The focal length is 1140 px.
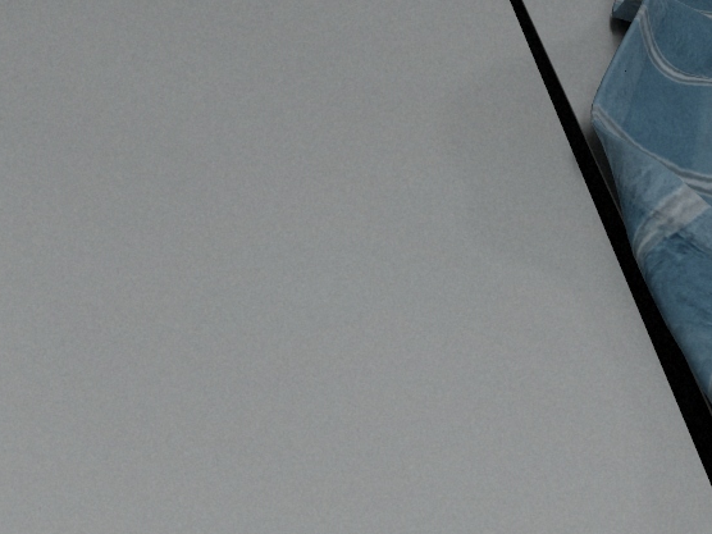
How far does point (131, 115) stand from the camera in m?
0.418

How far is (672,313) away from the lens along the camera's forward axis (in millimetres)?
328

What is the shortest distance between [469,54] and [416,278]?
163mm

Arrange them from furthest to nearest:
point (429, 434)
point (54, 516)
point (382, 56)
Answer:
point (382, 56), point (429, 434), point (54, 516)

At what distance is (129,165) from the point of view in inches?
15.32

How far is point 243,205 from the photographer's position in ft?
1.227

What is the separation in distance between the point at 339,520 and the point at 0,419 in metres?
0.091

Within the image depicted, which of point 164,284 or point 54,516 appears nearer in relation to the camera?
point 54,516

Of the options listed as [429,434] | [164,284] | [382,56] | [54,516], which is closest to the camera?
[54,516]

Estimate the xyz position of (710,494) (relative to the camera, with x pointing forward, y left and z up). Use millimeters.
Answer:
(285, -85, -55)

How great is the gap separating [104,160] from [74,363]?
107 mm

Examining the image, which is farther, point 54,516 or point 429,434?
point 429,434

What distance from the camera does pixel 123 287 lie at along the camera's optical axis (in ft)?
1.093

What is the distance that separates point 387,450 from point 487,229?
10.9cm

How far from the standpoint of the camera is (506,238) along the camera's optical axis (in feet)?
1.213

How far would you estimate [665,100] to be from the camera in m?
0.420

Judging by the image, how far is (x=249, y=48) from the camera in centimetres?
47.1

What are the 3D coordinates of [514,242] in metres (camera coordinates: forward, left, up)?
(0.368, -0.050, 0.008)

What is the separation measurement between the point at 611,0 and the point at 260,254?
0.862 ft

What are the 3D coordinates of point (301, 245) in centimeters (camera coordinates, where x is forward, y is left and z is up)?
(35.8, 1.7, 0.7)

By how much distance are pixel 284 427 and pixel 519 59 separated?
24.2 cm

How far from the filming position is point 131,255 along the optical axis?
346 millimetres

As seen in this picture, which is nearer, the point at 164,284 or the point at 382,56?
the point at 164,284
